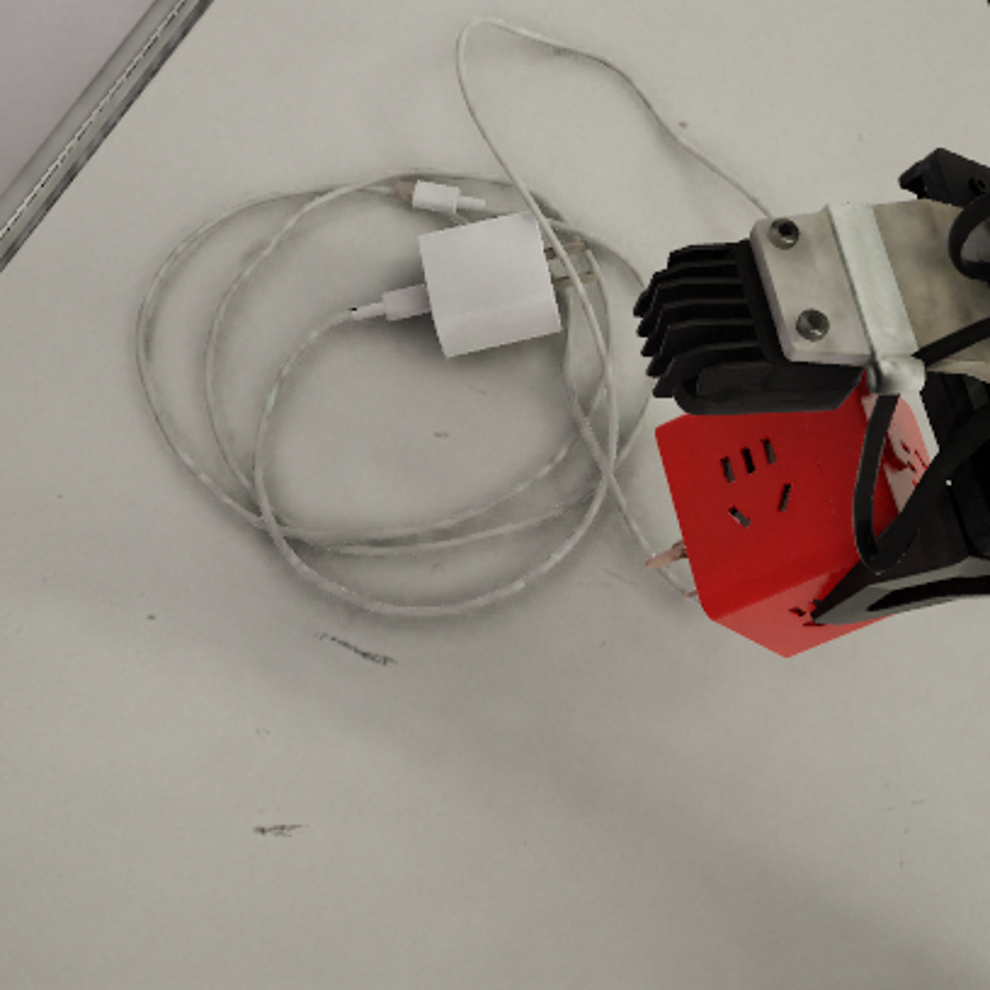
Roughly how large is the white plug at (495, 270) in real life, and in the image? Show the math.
Physical span ≈ 4.4 cm
Edge pixels: (484, 220), (512, 342)
Span in the image = √((512 − 484)² + (342 − 220)²) = 125 px
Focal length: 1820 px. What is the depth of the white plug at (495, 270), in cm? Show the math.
Distance = focal length × physical span ÷ span in the image = 1820 × 4.4 ÷ 125 = 64.1 cm
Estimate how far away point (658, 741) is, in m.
0.591
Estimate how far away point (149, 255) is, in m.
0.661
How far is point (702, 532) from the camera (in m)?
0.487
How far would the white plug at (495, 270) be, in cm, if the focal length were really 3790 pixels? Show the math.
Distance = focal length × physical span ÷ span in the image = 3790 × 4.4 ÷ 125 = 133.4 cm
